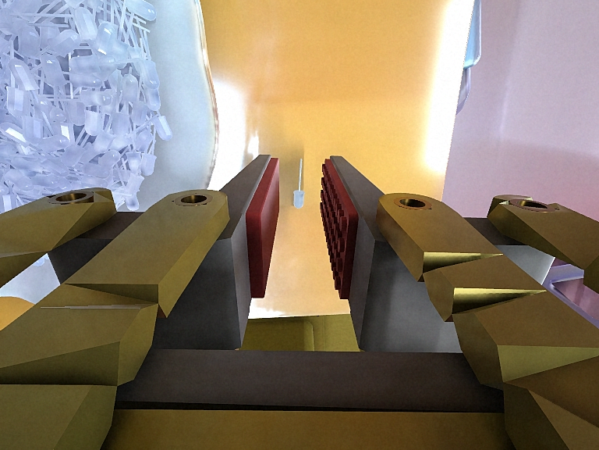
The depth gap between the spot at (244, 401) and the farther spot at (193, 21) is 6.6 cm.
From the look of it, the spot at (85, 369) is 1.8 cm from the camera.
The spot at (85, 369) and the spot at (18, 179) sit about 12.9 cm from each other.
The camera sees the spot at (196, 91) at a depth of 9.9 cm.
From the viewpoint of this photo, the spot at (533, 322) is 2.1 cm away.
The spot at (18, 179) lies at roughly 10.4 cm from the camera.
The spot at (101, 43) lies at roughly 9.0 cm from the camera.
